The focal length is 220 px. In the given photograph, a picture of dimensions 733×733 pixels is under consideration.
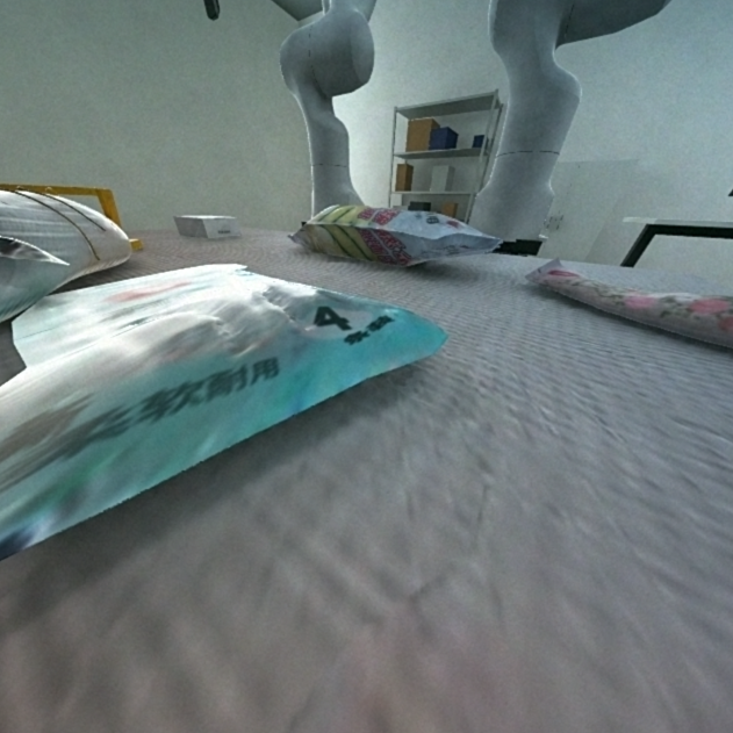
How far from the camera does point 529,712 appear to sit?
0.036m

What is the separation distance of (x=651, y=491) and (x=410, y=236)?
0.279 metres

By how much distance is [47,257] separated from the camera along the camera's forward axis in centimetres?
13.9

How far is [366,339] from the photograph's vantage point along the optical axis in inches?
3.57

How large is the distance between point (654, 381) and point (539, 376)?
0.192 ft

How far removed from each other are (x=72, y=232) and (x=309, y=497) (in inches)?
12.14

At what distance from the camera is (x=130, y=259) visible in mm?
308

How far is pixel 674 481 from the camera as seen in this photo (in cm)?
6.9

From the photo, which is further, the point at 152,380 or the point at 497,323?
the point at 497,323

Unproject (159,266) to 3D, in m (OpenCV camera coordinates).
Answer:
(-0.254, -0.123, 0.280)

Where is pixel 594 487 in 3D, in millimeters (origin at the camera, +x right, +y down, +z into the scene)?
(70, 37, 67)

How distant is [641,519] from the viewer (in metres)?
0.060

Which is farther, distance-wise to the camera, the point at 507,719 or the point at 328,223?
the point at 328,223

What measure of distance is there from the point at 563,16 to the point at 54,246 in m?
0.704

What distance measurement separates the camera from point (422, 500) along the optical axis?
0.208 feet

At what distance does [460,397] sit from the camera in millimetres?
99

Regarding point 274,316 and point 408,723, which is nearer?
point 408,723

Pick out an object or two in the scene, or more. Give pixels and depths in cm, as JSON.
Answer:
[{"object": "white box", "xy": [193, 229], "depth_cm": 50.6}]
